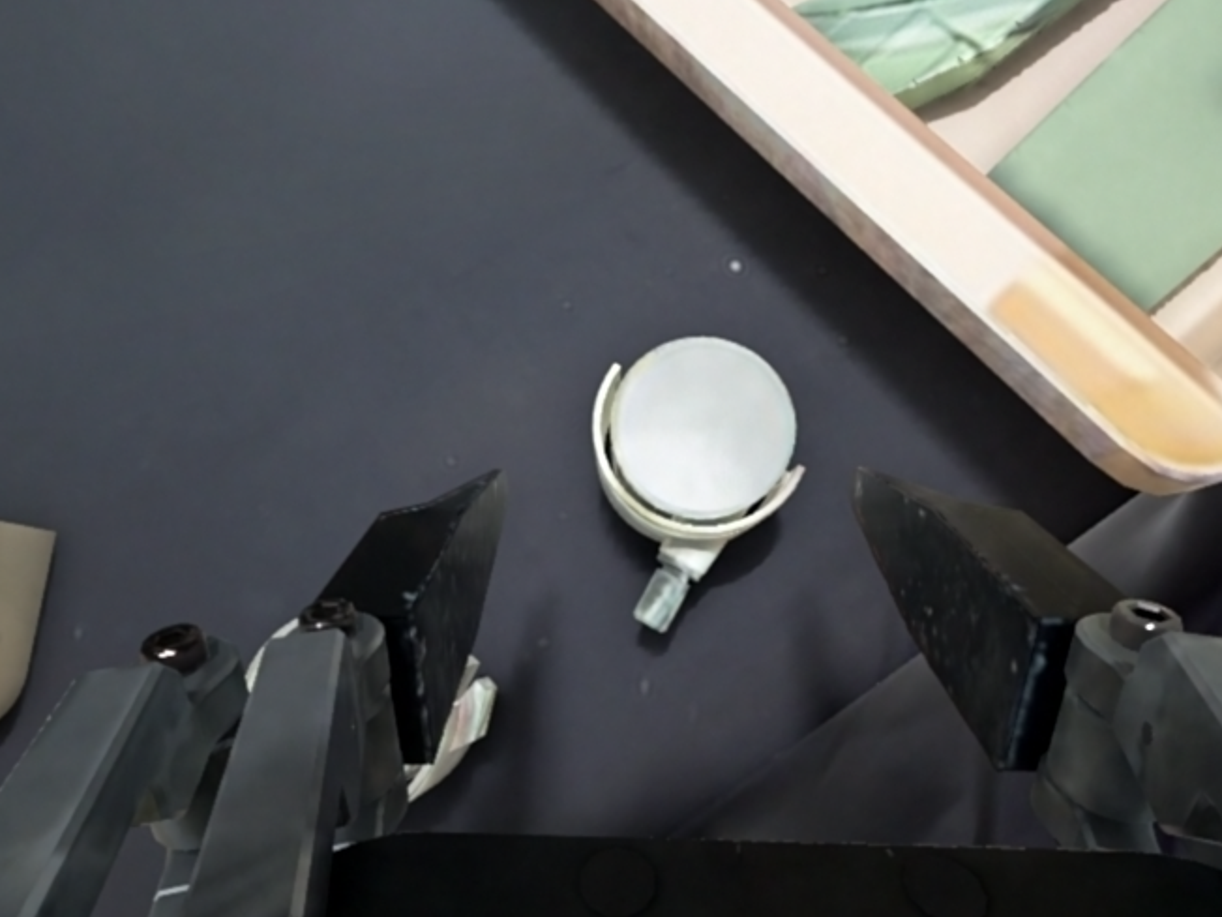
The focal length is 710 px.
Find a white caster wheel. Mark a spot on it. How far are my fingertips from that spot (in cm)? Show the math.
Where the fingertips would meet: at (677, 478), depth: about 13.5 cm
White caster wheel: at (685, 432), depth: about 16.0 cm
Forward = object depth - fingertip depth = 16.0 - 13.5 = 2.5 cm
Right of the fingertips: about 0.5 cm
Down from the fingertips: about -1.0 cm
Total distance = sqrt(forward^2 + right^2 + down^2) = sqrt(2.5^2 + 0.5^2 + (-1.0)^2) = 2.7 cm
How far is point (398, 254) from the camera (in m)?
0.217
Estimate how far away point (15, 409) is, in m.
0.211
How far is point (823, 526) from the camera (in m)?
0.191
